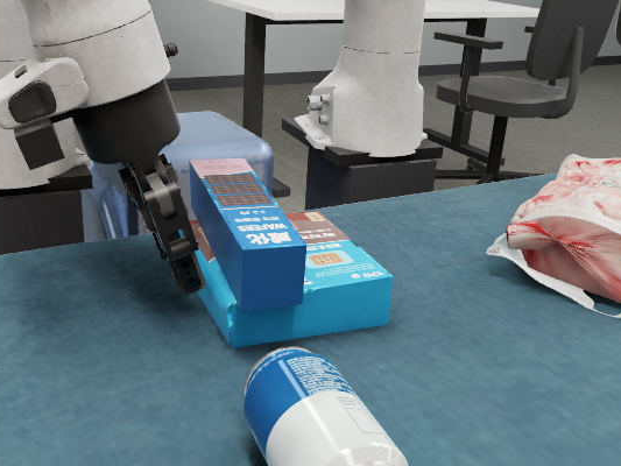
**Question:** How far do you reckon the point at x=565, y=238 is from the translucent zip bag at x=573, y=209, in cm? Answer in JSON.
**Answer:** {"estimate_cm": 2.7}

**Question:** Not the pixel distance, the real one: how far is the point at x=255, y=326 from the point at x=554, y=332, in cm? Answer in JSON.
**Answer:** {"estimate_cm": 25.3}

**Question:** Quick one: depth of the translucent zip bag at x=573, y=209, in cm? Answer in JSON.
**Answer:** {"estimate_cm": 66.4}

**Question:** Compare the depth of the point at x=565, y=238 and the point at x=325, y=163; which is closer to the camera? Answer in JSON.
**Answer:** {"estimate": "point at x=565, y=238"}

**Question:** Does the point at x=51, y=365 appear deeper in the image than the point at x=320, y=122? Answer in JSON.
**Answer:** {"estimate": false}

